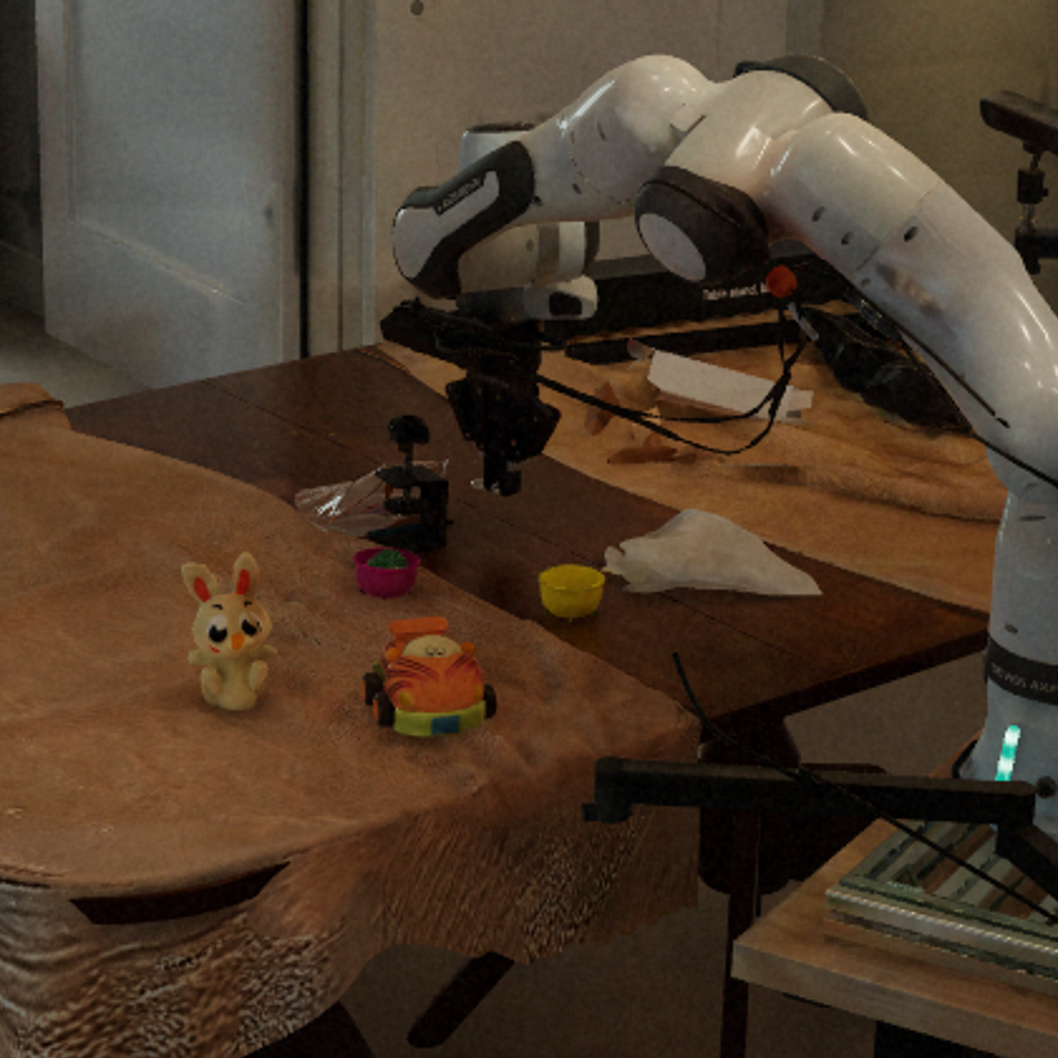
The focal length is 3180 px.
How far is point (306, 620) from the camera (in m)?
2.786
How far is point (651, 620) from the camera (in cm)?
287.5
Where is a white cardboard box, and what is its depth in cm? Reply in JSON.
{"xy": [686, 379], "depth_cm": 334.2}
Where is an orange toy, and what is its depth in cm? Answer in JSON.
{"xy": [421, 683], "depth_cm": 257.8}
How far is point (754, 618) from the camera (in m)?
2.897
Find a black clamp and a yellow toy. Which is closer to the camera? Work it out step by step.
Black clamp: at (424, 505), depth ≈ 299.7 cm
Yellow toy: at (240, 623), depth ≈ 258.4 cm
Comparison: 258.4 < 299.7
Closer: yellow toy
